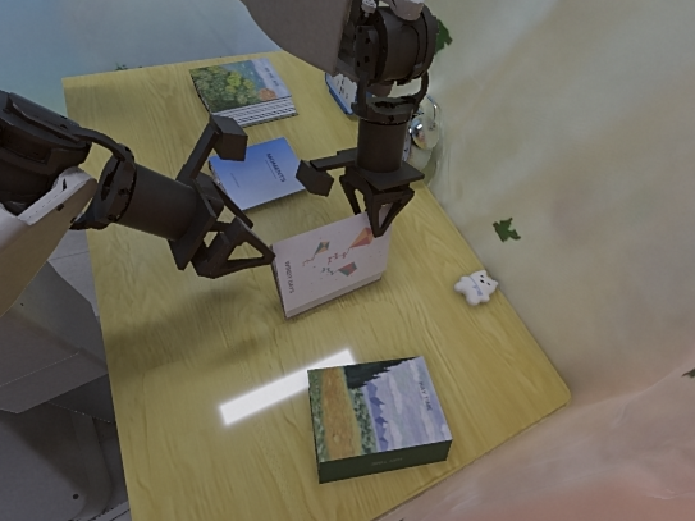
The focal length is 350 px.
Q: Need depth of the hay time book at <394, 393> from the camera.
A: The depth of the hay time book at <394, 393> is 458 millimeters.
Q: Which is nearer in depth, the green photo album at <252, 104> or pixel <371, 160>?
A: The nearer to the camera, of the green photo album at <252, 104> and pixel <371, 160>, is pixel <371, 160>.
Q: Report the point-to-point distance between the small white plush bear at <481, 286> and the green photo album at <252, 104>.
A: Going straight from the small white plush bear at <481, 286> to the green photo album at <252, 104> covers 590 millimeters.
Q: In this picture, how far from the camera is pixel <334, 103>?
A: The camera sees pixel <334, 103> at a depth of 847 millimeters.
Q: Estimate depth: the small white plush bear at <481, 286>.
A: The camera's distance to the small white plush bear at <481, 286> comes out to 590 millimeters.
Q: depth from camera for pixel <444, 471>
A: The depth at pixel <444, 471> is 434 millimeters.
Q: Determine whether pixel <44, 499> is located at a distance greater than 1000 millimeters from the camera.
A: no
